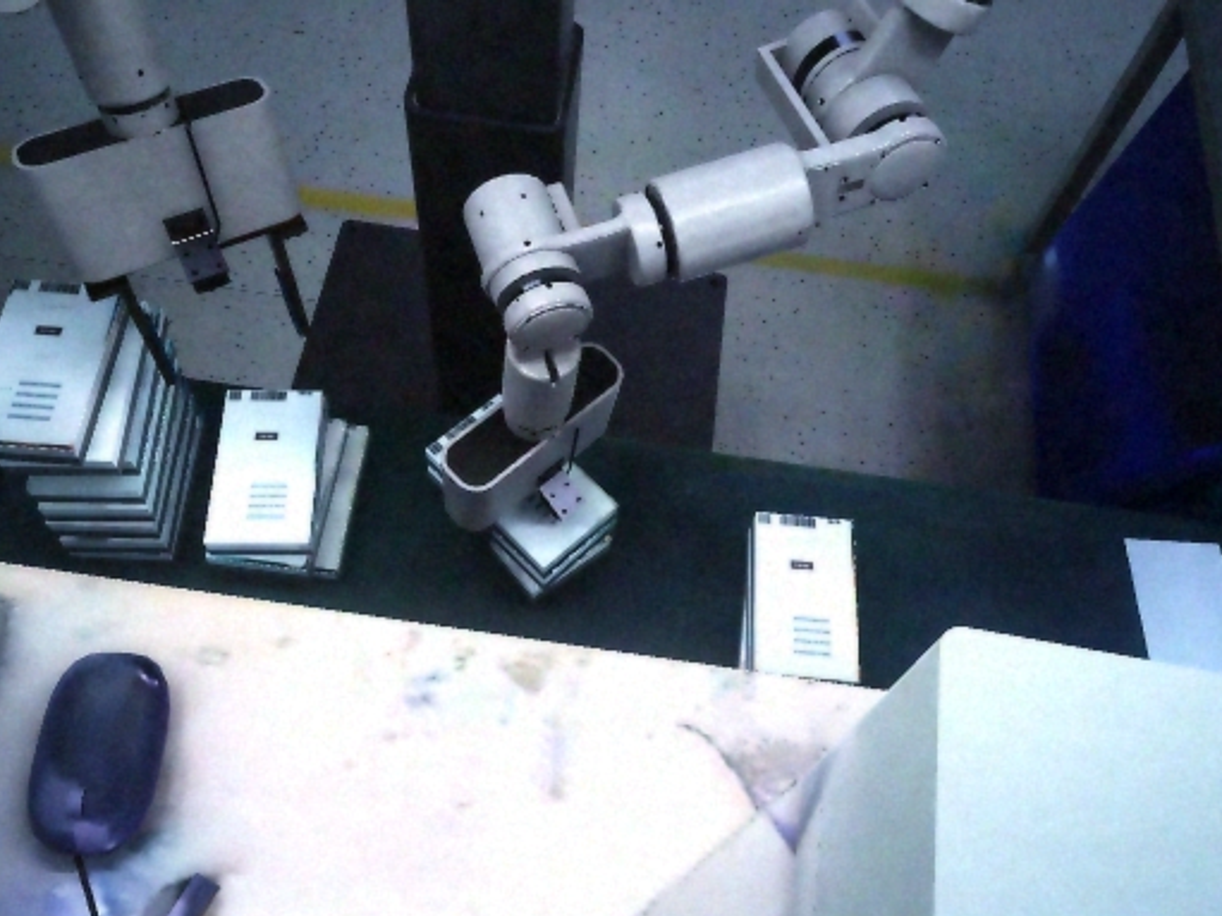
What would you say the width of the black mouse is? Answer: 55 mm.
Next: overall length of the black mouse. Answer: 90 mm.
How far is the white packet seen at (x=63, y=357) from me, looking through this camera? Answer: 864 mm.
